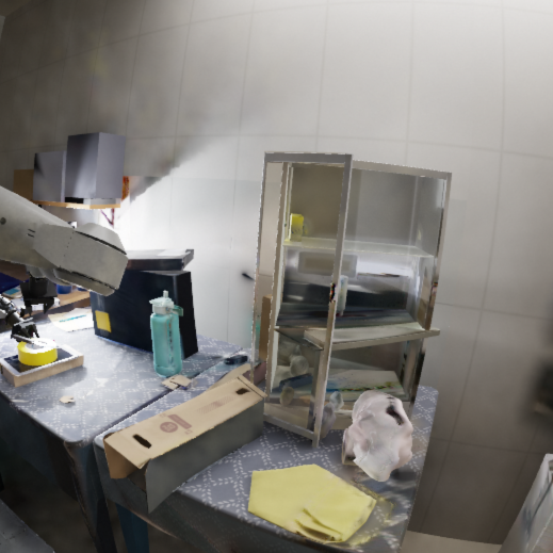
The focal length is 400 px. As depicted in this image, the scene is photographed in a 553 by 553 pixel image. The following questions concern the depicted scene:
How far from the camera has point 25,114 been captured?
6.557 ft

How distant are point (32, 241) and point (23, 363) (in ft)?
2.593

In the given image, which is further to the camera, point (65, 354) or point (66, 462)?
point (65, 354)

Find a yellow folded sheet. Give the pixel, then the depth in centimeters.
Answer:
(303, 510), 68.1 centimeters

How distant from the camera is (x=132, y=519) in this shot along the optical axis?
891 millimetres

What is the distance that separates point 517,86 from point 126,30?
5.603ft

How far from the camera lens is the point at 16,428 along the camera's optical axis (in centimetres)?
94.4

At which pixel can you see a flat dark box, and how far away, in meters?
(140, 259), 1.270 meters

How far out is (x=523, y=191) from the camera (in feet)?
3.362

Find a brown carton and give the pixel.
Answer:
(178, 441)

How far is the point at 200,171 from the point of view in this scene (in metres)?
1.493

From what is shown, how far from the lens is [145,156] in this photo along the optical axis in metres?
1.603

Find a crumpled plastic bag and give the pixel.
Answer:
[376, 418]

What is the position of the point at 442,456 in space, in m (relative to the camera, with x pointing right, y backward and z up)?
(0.602, -1.271, -0.674)

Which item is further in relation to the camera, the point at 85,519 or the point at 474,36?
the point at 474,36

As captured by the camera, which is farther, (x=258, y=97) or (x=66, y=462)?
(x=258, y=97)

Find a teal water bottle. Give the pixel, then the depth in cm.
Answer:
(167, 353), 120.3 cm

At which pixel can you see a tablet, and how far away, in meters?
(17, 368), 1.037 meters

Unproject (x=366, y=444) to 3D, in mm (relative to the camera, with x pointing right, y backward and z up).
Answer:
(186, -778, -361)

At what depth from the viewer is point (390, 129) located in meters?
1.169

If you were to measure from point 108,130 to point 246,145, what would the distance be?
78.4cm

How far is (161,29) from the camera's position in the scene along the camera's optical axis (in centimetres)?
147.5

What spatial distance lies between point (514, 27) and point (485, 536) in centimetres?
192.1
